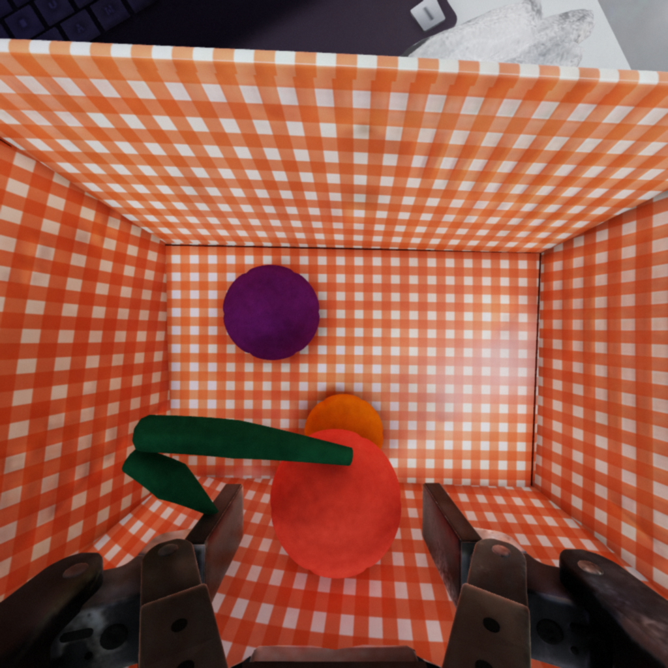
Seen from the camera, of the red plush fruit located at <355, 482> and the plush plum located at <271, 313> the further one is the plush plum.
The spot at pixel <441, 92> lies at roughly 8.5 cm from the camera.
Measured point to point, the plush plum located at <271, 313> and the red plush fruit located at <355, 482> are 7.9 cm apart.
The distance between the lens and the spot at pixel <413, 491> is 16.5 cm.
